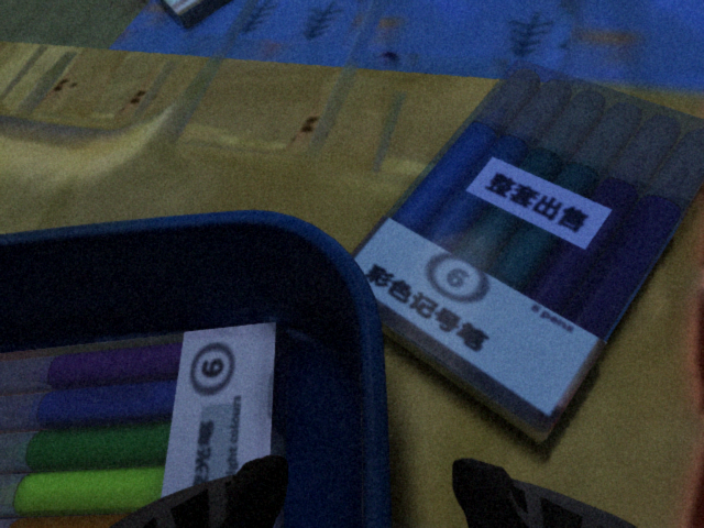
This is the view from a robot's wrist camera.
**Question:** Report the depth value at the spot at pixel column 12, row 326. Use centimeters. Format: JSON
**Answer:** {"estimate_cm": 20.4}

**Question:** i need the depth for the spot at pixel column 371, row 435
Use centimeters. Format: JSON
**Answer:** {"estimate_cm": 10.7}

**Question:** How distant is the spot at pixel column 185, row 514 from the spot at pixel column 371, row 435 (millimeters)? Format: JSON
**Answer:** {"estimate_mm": 43}

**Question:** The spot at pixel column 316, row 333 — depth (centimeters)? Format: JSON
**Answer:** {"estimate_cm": 18.2}

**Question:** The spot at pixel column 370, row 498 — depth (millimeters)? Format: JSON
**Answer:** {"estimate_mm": 101}

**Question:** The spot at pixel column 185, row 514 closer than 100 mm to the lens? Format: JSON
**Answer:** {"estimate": true}

